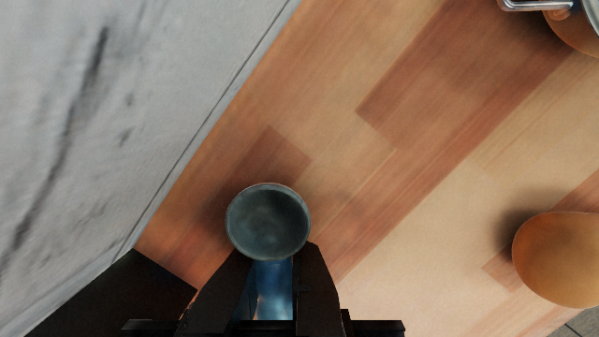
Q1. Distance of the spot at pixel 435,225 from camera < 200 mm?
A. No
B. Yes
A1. B. Yes

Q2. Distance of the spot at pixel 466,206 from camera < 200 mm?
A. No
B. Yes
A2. B. Yes

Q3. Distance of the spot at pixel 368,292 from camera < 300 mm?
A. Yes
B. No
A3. A. Yes

